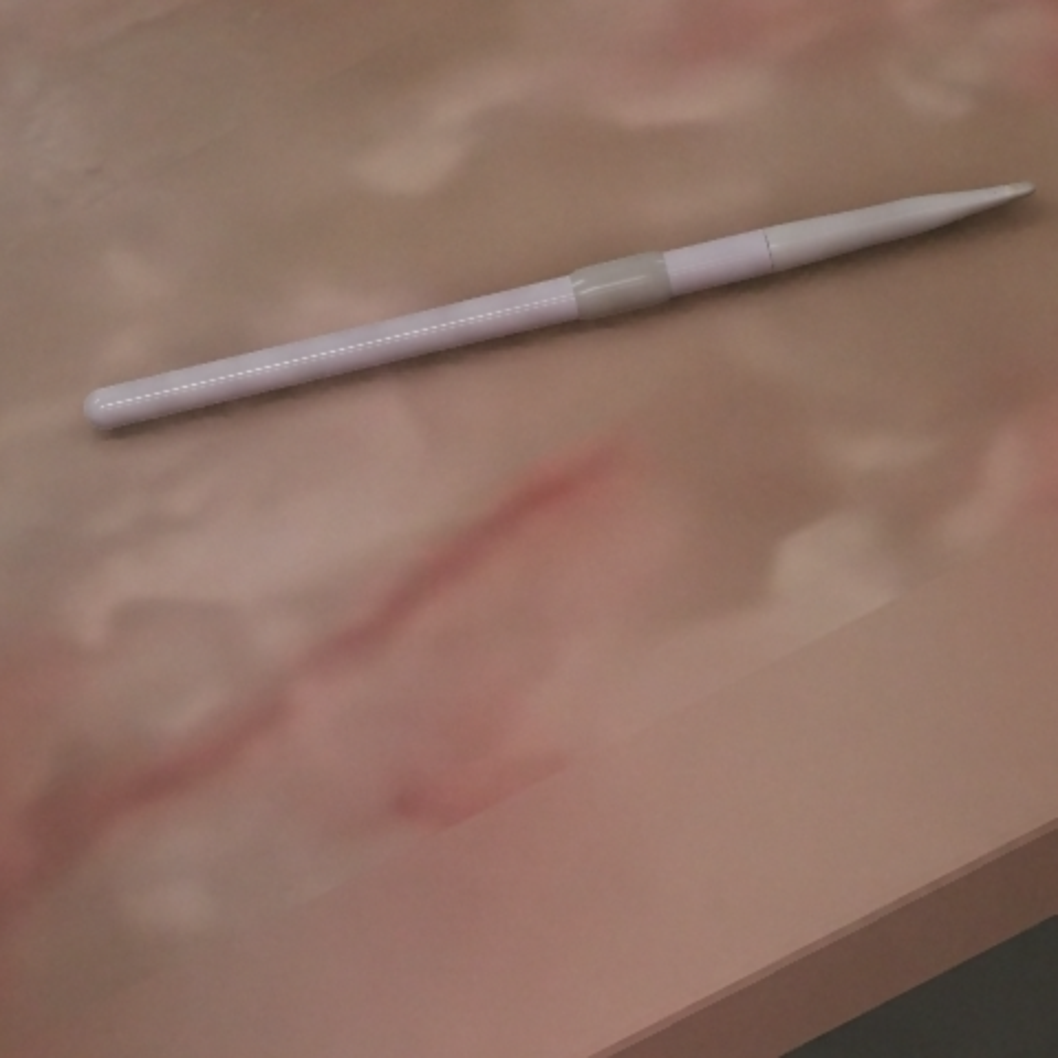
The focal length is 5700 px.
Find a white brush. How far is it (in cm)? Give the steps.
Location: (188, 384)
Opposite edges: (86, 419), (1032, 183)
Size in the image = sqrt((1032 - 86)^2 + (419 - 183)^2) = 975 px
Real size ≈ 15.2 cm
Depth = focal length * real size / size in the image = 5700 * 15.2 / 975 = 88.9 cm
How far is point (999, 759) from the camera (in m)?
0.820
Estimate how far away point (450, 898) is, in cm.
81.9
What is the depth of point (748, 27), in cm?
92.9
